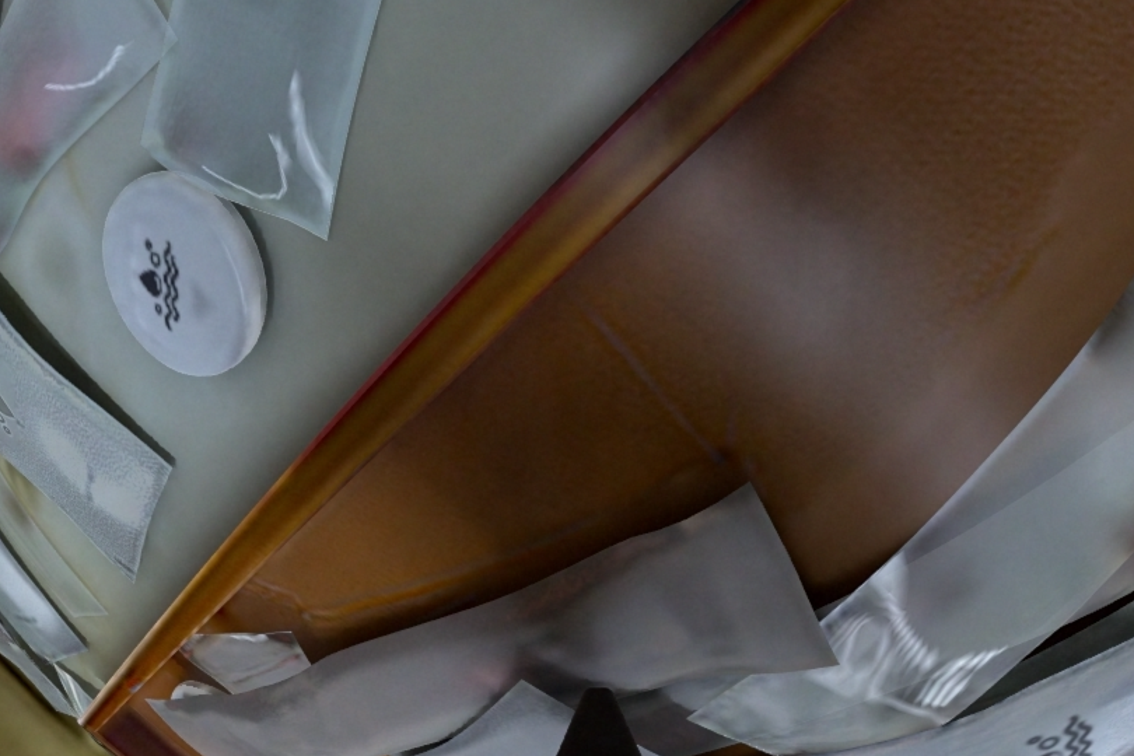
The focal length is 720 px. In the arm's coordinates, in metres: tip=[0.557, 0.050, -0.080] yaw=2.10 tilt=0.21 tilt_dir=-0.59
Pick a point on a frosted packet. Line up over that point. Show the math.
Frosted packet: at (650, 629)
Going straight down, the gripper lands at: (609, 661)
Offset right in the image ≈ 0.007 m
Offset up in the image ≈ 0.008 m
Image right, in the arm's axes = (cos(yaw), sin(yaw)) = (cos(2.10), sin(2.10)) = (-0.505, 0.863)
Image up, in the arm's axes = (-sin(yaw), cos(yaw)) = (-0.863, -0.505)
Move = offset right * image right + offset up * image up = 0.007 * (-0.505, 0.863) + 0.008 * (-0.863, -0.505) = (-0.010, 0.002) m
Target = tip + move = (0.557, 0.050) + (-0.010, 0.002) = (0.547, 0.052) m
Distance to move = sqrt((-0.010)^2 + 0.002^2) = 0.010 m
Lined up before moving (within 0.02 m)? 0.010 < 0.02, so yes
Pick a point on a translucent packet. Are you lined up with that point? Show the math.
Translucent packet: at (111, 28)
Going straight down, the gripper lands at: (609, 661)
Offset right in the image ≈ -0.100 m
Offset up in the image ≈ 0.120 m
Image right, in the arm's axes = (cos(yaw), sin(yaw)) = (cos(2.10), sin(2.10)) = (-0.505, 0.863)
Image up, in the arm's axes = (-sin(yaw), cos(yaw)) = (-0.863, -0.505)
Move = offset right * image right + offset up * image up = -0.100 * (-0.505, 0.863) + 0.120 * (-0.863, -0.505) = (-0.053, -0.147) m
Target = tip + move = (0.557, 0.050) + (-0.053, -0.147) = (0.504, -0.097) m
Distance to move = sqrt((-0.053)^2 + (-0.147)^2) = 0.156 m
Lined up (within 0.02 m)? 0.156 >= 0.02, so no
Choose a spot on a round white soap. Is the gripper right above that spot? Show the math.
Round white soap: at (160, 289)
Going straight down, the gripper lands at: (609, 661)
Offset right in the image ≈ -0.091 m
Offset up in the image ≈ 0.068 m
Image right, in the arm's axes = (cos(yaw), sin(yaw)) = (cos(2.10), sin(2.10)) = (-0.505, 0.863)
Image up, in the arm's axes = (-sin(yaw), cos(yaw)) = (-0.863, -0.505)
Move = offset right * image right + offset up * image up = -0.091 * (-0.505, 0.863) + 0.068 * (-0.863, -0.505) = (-0.013, -0.113) m
Target = tip + move = (0.557, 0.050) + (-0.013, -0.113) = (0.544, -0.063) m
Distance to move = sqrt((-0.013)^2 + (-0.113)^2) = 0.114 m
Lined up (within 0.02 m)? 0.114 >= 0.02, so no
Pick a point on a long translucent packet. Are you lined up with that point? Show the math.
Long translucent packet: at (228, 38)
Going straight down, the gripper lands at: (609, 661)
Offset right in the image ≈ -0.068 m
Offset up in the image ≈ 0.114 m
Image right, in the arm's axes = (cos(yaw), sin(yaw)) = (cos(2.10), sin(2.10)) = (-0.505, 0.863)
Image up, in the arm's axes = (-sin(yaw), cos(yaw)) = (-0.863, -0.505)
Move = offset right * image right + offset up * image up = -0.068 * (-0.505, 0.863) + 0.114 * (-0.863, -0.505) = (-0.064, -0.116) m
Target = tip + move = (0.557, 0.050) + (-0.064, -0.116) = (0.493, -0.066) m
Distance to move = sqrt((-0.064)^2 + (-0.116)^2) = 0.132 m
Lined up (within 0.02 m)? 0.132 >= 0.02, so no
